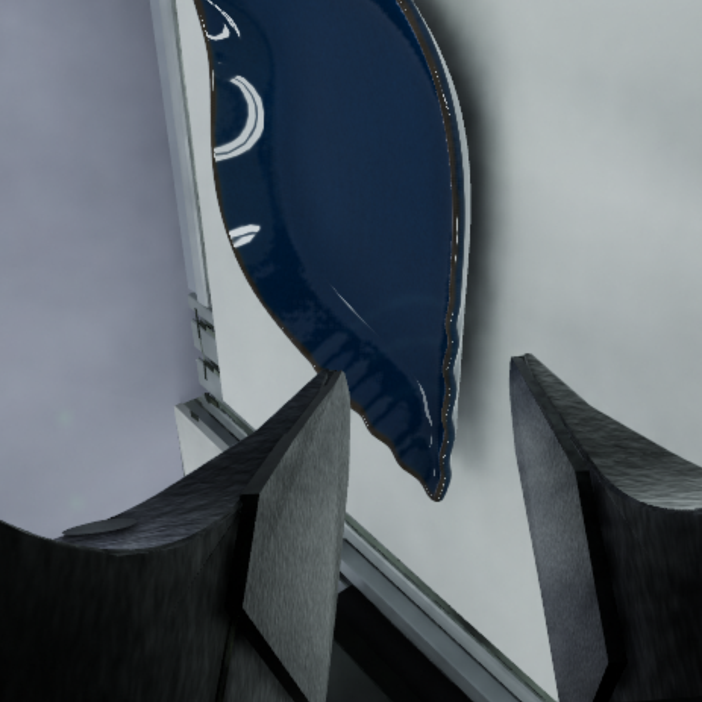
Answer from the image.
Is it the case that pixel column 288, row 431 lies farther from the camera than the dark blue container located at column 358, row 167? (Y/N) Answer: N.
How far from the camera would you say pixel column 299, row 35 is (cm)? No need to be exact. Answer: 29 centimetres.
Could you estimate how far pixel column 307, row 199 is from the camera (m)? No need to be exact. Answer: 0.32 metres.
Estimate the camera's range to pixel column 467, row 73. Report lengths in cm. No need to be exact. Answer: 23 centimetres.
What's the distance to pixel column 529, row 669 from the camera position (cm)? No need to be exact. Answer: 32 centimetres.
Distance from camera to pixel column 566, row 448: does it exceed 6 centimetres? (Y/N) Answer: Y.
